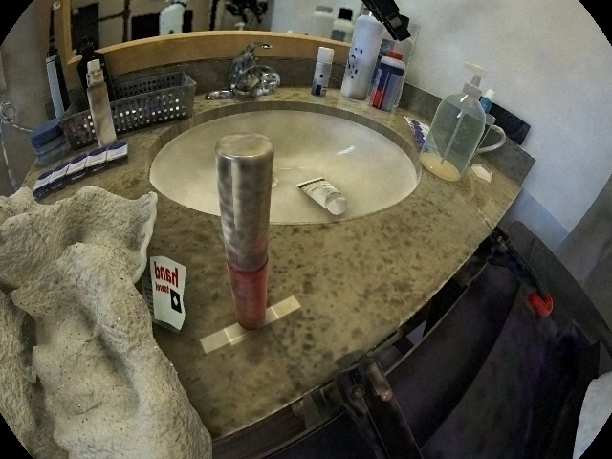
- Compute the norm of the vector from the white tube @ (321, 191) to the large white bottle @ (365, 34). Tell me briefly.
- Roughly 404 millimeters.
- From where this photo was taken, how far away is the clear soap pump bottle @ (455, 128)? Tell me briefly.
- About 270 millimeters from the camera.
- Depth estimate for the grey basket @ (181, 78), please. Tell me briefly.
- Roughly 388 millimeters.
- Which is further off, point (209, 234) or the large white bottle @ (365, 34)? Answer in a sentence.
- I'd go with the large white bottle @ (365, 34).
